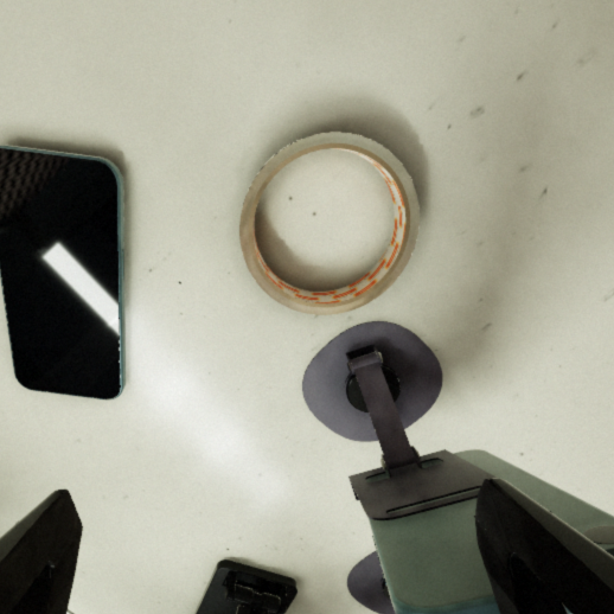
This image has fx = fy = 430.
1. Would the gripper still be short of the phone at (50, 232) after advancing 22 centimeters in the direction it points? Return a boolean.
false
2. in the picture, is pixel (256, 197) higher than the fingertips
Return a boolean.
true
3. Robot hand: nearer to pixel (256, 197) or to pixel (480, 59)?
pixel (256, 197)
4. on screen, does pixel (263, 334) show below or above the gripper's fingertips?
above
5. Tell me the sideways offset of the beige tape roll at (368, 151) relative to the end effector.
4.7 centimeters right
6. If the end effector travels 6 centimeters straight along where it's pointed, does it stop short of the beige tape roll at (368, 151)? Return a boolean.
true
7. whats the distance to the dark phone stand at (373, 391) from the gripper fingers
16.3 centimeters
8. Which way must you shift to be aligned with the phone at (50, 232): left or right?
left
